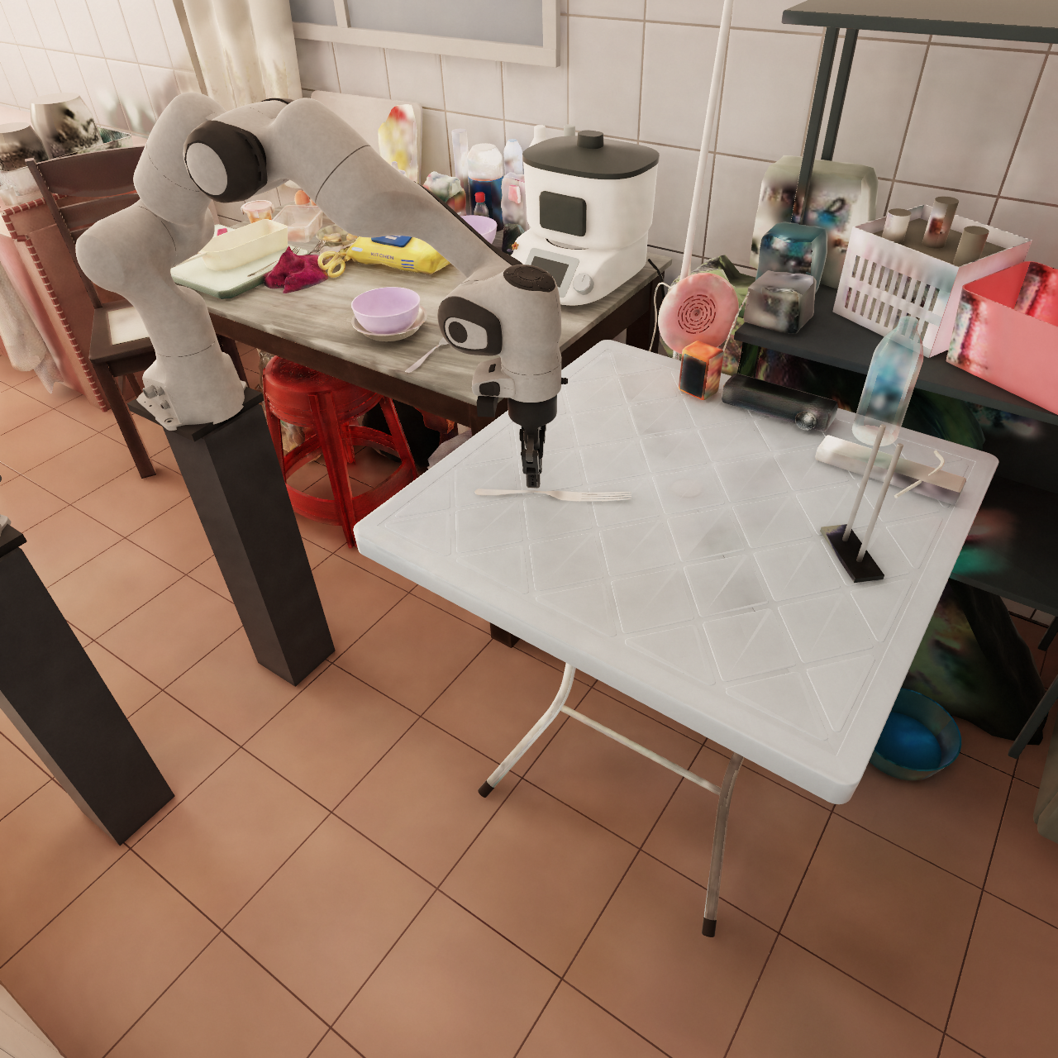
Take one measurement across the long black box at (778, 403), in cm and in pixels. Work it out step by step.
Real size ≈ 20.8 cm
Edges: (723, 388), (833, 419)
Size in the image = √((833 - 723)² + (419 - 388)²) = 114 px
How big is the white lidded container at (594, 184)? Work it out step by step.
Real size ≈ 29.9 cm
Edges: (524, 182), (654, 196)
Size in the image = √((654 - 524)² + (196 - 182)²) = 131 px
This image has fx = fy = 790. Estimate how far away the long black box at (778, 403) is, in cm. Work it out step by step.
Depth = focal length × real size / size in the image = 790 × 20.8 / 114 = 144.1 cm
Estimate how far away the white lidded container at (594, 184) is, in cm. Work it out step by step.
Depth = focal length × real size / size in the image = 790 × 29.9 / 131 = 180.3 cm
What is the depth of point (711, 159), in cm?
187.4
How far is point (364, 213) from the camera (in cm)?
107.7
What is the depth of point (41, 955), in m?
1.528
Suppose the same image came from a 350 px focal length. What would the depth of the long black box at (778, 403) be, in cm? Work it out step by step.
Depth = focal length × real size / size in the image = 350 × 20.8 / 114 = 63.9 cm
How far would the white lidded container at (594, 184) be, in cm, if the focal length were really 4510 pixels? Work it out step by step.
Depth = focal length × real size / size in the image = 4510 × 29.9 / 131 = 1029.4 cm
